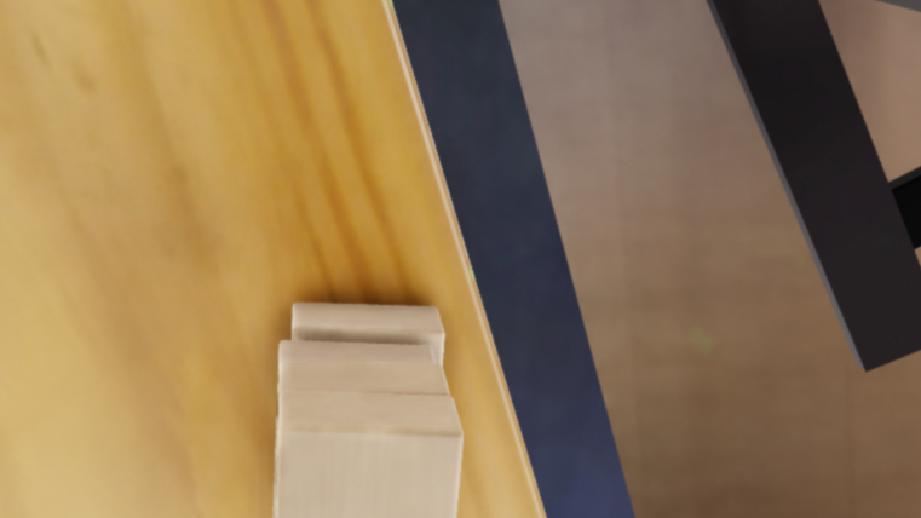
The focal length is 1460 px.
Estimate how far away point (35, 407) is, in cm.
25.8
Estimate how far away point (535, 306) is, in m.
0.806
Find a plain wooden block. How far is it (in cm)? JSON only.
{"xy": [328, 328], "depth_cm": 23.8}
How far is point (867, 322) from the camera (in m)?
1.076
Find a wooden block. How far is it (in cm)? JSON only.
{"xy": [378, 490], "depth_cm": 19.9}
